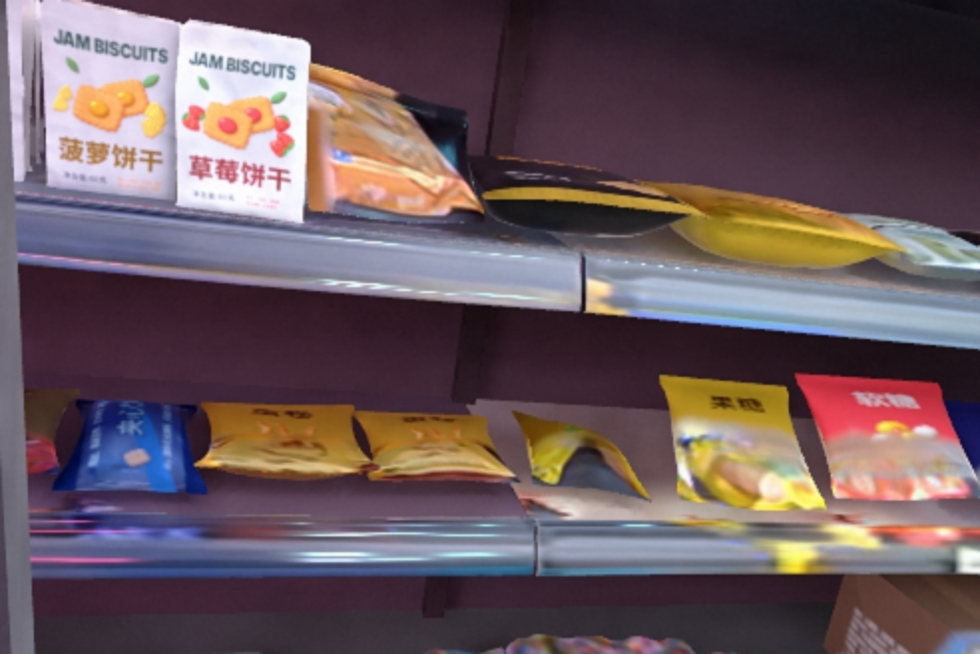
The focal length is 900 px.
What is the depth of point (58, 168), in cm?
70.6
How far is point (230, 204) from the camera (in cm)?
72.0
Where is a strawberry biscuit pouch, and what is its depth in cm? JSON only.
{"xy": [240, 82], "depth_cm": 71.3}
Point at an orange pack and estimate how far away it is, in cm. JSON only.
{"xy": [353, 138], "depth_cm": 77.7}
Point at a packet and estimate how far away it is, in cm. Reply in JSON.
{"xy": [124, 439], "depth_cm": 83.0}
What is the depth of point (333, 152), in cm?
76.8
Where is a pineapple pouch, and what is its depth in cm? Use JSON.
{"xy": [96, 64], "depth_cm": 69.6}
